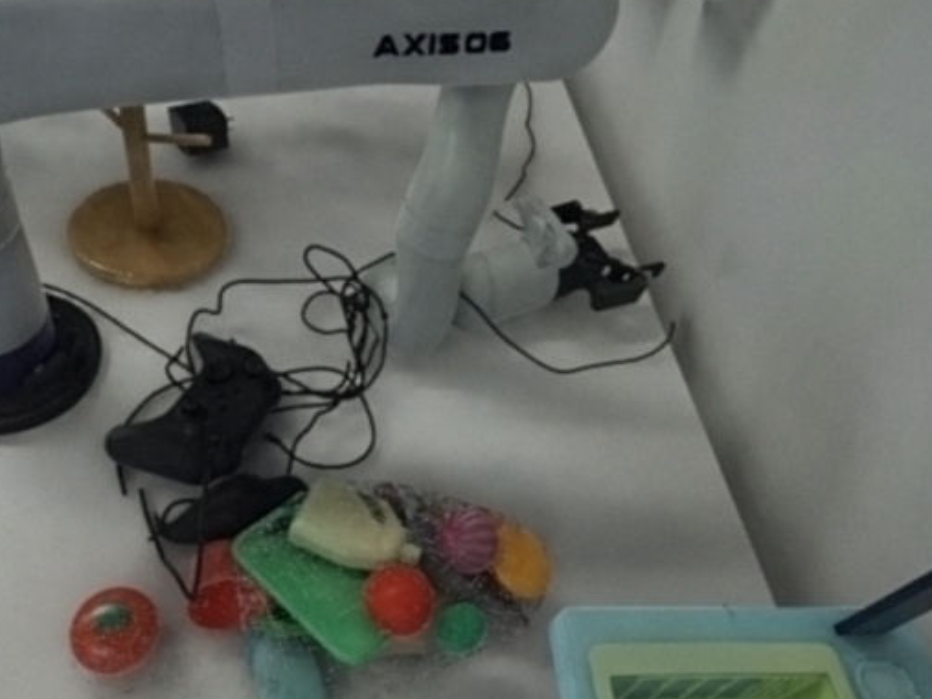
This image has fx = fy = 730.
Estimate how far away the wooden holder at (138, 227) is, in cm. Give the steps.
Physical size ≈ 14.4 cm
Opposite edges: (104, 187), (229, 226)
Apparent size = √((229 − 104)² + (226 − 187)²) = 131 px
Depth = focal length × physical size / apparent size = 730 × 14.4 / 131 = 80.2 cm
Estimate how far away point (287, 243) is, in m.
0.817
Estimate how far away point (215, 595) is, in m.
0.562
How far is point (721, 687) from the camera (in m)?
0.506
